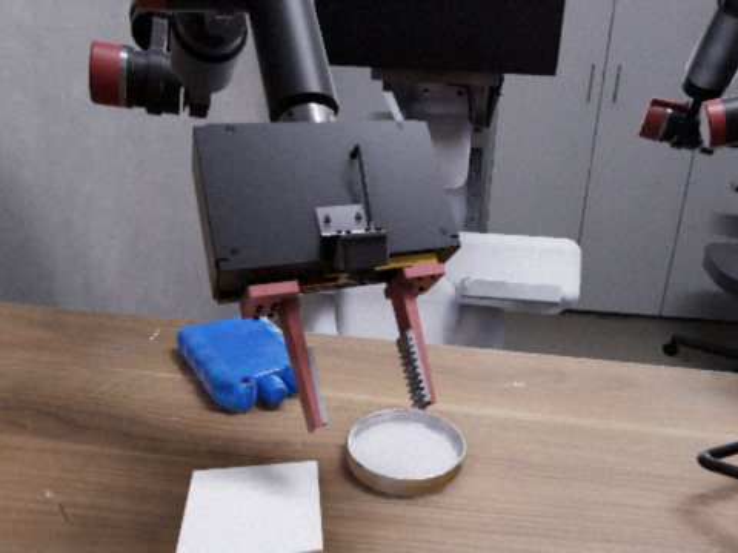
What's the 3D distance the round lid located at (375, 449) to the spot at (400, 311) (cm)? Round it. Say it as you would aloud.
Fifteen centimetres.
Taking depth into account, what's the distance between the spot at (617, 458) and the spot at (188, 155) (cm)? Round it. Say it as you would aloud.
One hundred sixty centimetres.
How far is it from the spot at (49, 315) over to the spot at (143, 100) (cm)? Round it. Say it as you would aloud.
Twenty-five centimetres.
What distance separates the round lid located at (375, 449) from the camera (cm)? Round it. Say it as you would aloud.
Forty-six centimetres.
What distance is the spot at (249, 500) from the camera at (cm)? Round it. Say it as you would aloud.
Thirty-two centimetres.
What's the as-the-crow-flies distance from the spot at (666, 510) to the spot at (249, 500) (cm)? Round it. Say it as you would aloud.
Twenty-eight centimetres.
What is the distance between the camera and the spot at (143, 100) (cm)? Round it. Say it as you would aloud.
Sixty-five centimetres.
